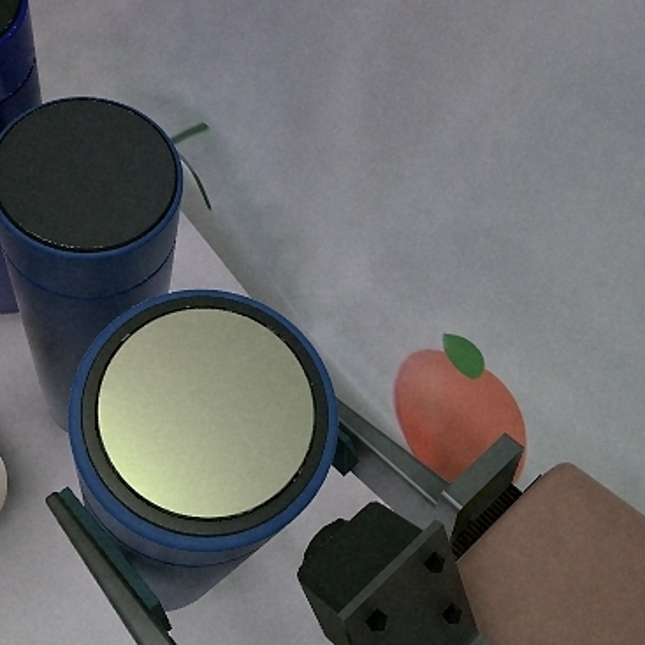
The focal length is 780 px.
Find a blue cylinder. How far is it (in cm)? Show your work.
Location: (90, 217)
Edges: (84, 96), (84, 296)
Apparent size = 296 − 96 = 200 px
Actual size ≈ 6.9 cm
Distance = focal length × actual size ÷ apparent size = 780 × 6.9 ÷ 200 = 26.9 cm
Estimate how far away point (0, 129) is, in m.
0.312
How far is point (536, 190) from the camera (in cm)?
30.0
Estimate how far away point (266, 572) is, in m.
0.427
